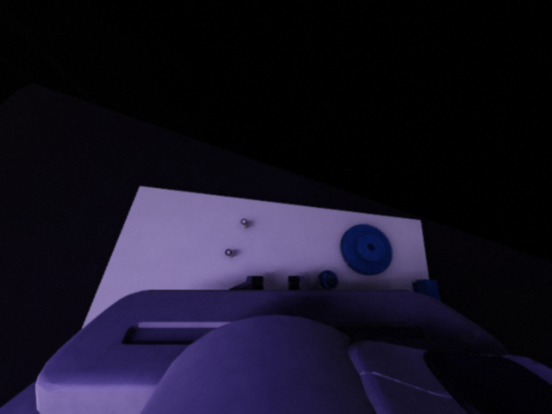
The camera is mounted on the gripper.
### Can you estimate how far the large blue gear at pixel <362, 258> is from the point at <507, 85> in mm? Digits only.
516

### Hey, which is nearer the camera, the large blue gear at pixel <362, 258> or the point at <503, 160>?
large blue gear at pixel <362, 258>

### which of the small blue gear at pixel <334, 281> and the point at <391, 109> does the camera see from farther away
point at <391, 109>

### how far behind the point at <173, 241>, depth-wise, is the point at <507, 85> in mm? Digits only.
164

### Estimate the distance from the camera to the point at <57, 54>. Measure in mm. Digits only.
840

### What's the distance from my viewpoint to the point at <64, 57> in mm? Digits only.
840

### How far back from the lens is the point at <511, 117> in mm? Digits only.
469

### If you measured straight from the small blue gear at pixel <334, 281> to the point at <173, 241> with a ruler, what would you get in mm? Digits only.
198

